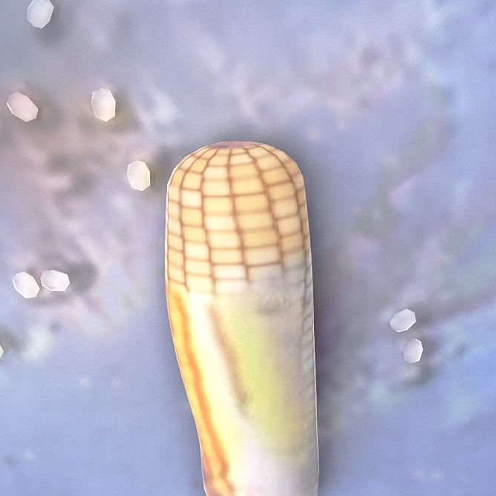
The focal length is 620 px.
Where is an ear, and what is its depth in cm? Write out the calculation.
Location: (249, 427)
Edges: (176, 357), (314, 351)
Size in pixels = √((314 − 176)² + (357 − 351)²) = 138 px
Real size ≈ 4.2 cm
Distance = focal length × real size / size in pixels = 620 × 4.2 / 138 = 18.9 cm
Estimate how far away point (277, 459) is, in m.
0.191
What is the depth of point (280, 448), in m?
0.190
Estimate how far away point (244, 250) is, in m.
0.167
